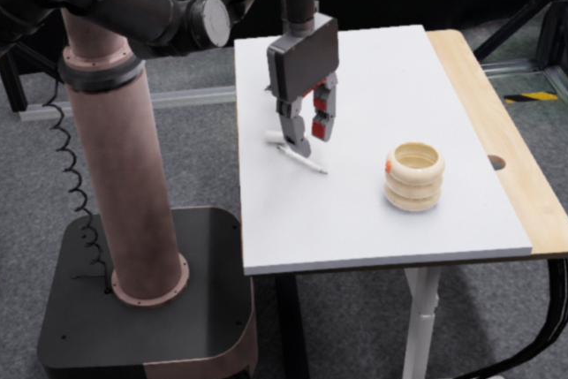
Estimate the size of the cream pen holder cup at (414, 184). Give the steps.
Physical size ~ 13.1 cm
Endpoints: (413, 211), (416, 141)
Size in pixels = sqrt((416 - 413)**2 + (211 - 141)**2) = 70 px
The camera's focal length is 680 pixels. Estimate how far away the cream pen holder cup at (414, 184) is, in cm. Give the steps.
Distance from the camera = focal length * physical size / size in pixels = 680 * 13.1 / 70 = 127.3 cm
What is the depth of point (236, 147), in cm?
244.8
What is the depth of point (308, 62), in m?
1.206
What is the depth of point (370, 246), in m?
1.201
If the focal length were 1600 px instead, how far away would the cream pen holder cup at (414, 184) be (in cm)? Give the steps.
Distance from the camera = focal length * physical size / size in pixels = 1600 * 13.1 / 70 = 299.4 cm
